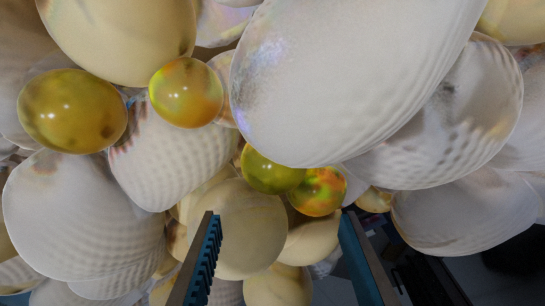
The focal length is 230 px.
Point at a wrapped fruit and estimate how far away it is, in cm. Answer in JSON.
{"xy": [69, 240], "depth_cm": 16.0}
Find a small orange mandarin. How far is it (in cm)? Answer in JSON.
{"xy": [192, 90], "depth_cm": 13.4}
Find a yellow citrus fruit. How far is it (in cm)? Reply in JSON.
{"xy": [68, 117], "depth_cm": 12.4}
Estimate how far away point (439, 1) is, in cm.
6.9
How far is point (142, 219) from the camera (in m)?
0.194
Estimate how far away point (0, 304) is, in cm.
120.5
